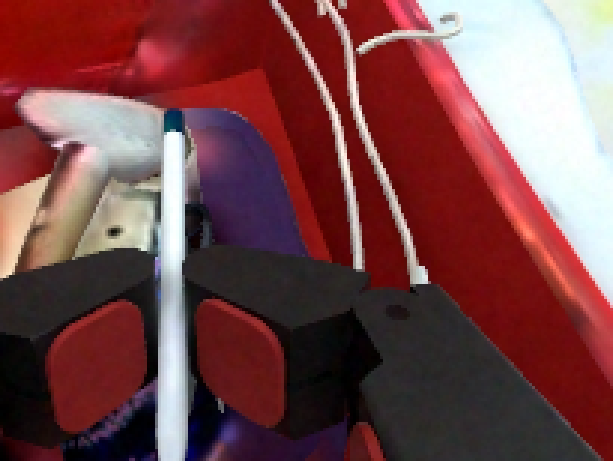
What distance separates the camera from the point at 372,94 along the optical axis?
0.249 m

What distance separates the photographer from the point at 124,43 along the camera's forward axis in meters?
0.294

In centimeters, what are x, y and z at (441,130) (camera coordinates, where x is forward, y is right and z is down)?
(21.2, 5.4, -4.7)

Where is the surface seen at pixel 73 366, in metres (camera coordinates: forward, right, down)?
(0.122, -0.065, 0.036)

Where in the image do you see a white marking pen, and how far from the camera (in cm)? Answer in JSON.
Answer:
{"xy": [174, 360], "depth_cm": 14.5}

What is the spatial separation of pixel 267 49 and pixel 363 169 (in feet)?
0.499

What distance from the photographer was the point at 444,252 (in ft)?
0.742

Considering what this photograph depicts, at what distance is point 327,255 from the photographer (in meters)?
0.319

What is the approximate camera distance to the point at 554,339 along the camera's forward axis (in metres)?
0.189

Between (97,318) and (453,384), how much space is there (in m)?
0.088

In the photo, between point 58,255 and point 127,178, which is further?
point 127,178

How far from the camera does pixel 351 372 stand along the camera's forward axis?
0.450ft

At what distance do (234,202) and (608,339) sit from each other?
179 mm

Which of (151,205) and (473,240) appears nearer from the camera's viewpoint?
(473,240)

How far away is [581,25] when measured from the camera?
0.815ft

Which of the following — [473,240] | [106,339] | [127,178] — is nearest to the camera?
[106,339]

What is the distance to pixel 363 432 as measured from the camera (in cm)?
10.4

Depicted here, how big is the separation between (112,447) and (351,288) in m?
0.160
